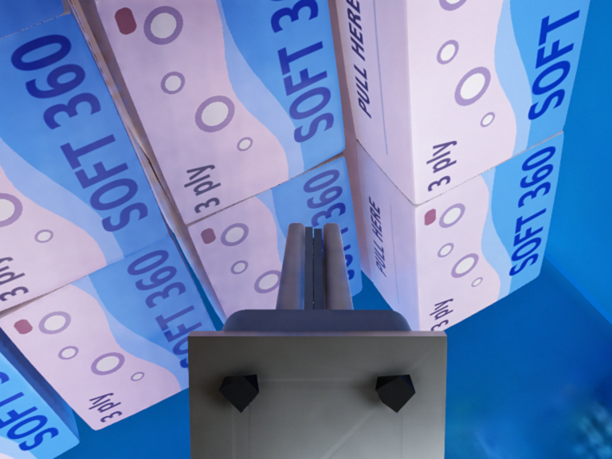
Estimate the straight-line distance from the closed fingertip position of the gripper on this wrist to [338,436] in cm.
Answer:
11.5

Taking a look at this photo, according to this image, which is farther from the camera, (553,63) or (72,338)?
(72,338)

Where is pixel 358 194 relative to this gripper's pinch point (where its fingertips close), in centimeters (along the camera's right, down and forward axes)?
(2.7, -2.9, 20.9)

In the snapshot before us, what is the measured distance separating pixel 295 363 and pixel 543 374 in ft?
1.34

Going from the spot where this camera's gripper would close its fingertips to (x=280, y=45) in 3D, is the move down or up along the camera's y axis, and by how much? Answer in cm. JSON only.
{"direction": "up", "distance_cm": 8.6}

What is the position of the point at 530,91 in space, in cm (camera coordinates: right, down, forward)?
(9.8, -6.0, 31.5)

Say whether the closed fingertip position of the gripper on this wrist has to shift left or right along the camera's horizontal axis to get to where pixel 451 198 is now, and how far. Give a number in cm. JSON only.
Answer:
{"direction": "right", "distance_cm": 6.6}

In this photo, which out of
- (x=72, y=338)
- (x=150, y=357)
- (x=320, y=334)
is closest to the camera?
(x=320, y=334)

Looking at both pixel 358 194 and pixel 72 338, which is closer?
pixel 72 338

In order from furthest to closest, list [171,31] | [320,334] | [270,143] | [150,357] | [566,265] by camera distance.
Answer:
[566,265], [150,357], [270,143], [171,31], [320,334]

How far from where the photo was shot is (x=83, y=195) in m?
0.30

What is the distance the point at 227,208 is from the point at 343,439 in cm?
27.5

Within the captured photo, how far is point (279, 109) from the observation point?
1.051 feet

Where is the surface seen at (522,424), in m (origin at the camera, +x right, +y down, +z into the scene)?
(0.131, 0.118, 0.435)

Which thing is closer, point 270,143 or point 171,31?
point 171,31

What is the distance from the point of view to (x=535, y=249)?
16.33 inches

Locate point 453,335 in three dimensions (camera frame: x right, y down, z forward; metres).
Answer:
(0.096, 0.069, 0.469)

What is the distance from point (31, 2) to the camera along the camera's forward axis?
0.788ft

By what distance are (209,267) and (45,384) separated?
0.376 ft

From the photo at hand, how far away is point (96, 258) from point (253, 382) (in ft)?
0.89

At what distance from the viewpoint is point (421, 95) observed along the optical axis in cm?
28.3

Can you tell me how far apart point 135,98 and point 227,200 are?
76mm

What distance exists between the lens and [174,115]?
29.8 centimetres

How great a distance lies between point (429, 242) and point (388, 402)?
0.944 ft

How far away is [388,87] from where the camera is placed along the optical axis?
0.29 meters

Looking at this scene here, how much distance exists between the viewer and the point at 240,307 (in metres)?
0.40

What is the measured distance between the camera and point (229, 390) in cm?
7.4
